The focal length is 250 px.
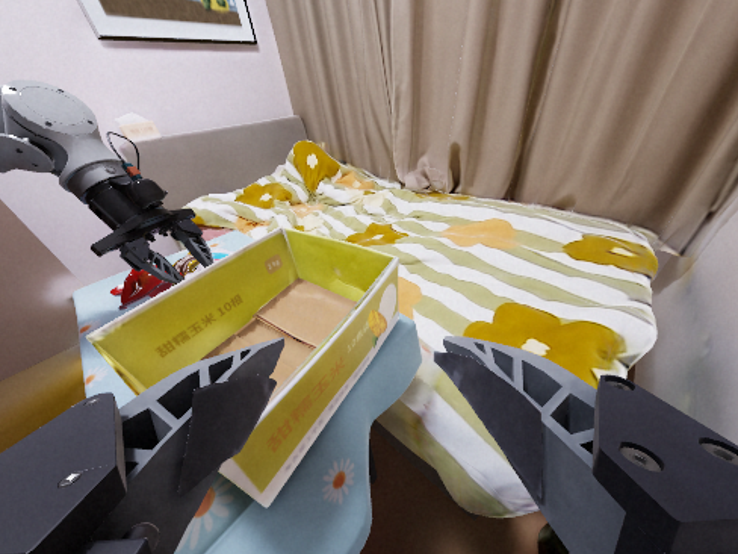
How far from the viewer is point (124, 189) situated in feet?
1.121

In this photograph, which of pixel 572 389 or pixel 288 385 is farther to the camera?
pixel 288 385

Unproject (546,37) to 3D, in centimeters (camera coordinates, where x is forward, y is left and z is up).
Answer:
(97.0, -68.5, 92.4)

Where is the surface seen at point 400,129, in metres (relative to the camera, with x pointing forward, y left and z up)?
(1.345, -0.165, 0.791)

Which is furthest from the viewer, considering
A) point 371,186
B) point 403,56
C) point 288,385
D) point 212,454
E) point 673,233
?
point 371,186

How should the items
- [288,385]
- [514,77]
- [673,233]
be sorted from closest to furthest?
1. [288,385]
2. [673,233]
3. [514,77]

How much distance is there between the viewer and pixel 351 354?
1.020 feet

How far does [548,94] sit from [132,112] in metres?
1.909

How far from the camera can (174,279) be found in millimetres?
386

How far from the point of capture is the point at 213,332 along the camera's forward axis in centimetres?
40.5

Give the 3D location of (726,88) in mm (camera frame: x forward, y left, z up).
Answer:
(743, -1058, 556)

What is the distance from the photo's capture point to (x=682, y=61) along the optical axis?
28.97 inches

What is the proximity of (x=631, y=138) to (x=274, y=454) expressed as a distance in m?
1.391

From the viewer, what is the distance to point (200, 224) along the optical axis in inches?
47.18

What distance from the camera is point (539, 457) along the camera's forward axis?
0.060 metres

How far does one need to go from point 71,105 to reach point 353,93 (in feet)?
5.034

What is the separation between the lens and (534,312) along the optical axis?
608 mm

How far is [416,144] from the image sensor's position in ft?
4.607

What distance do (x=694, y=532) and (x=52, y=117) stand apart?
57.2 centimetres

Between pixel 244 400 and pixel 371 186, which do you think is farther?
pixel 371 186

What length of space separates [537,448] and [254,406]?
89mm

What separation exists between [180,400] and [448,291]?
0.729 metres

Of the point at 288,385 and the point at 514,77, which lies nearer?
the point at 288,385
